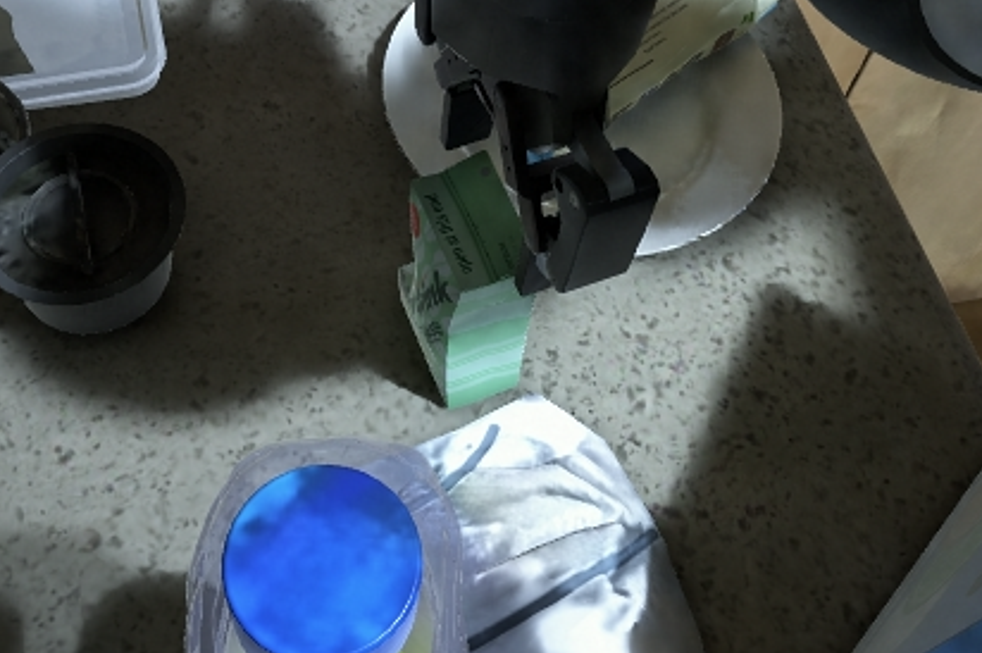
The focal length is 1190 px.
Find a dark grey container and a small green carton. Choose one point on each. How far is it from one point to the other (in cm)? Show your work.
Dark grey container: pixel (82, 232), depth ≈ 54.9 cm
Small green carton: pixel (477, 249), depth ≈ 49.1 cm
Gap across the image ≈ 18.0 cm
Depth gap = 54.9 − 49.1 = 5.8 cm
Straight-line distance = √(gap across the image² + depth gap²) = √(18.0² + 5.8²) = 18.9 cm
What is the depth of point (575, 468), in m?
0.542
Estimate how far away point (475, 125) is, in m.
0.498
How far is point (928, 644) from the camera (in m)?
0.377
